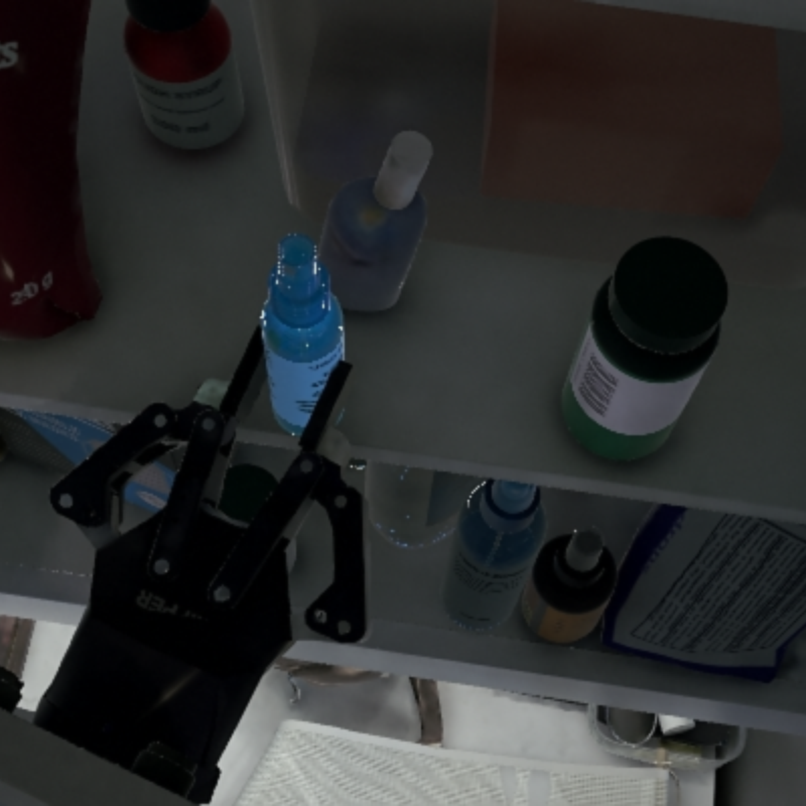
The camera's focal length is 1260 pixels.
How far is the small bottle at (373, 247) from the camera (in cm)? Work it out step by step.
True span ≈ 3.9 cm
Endpoints: (322, 230), (412, 260)
Span in the image = √((412 − 322)² + (260 − 230)²) = 95 px
Depth = focal length × true span ÷ span in the image = 1260 × 3.9 ÷ 95 = 51.7 cm
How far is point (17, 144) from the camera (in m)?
0.513
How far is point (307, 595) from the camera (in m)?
0.768
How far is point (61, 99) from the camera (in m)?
0.517
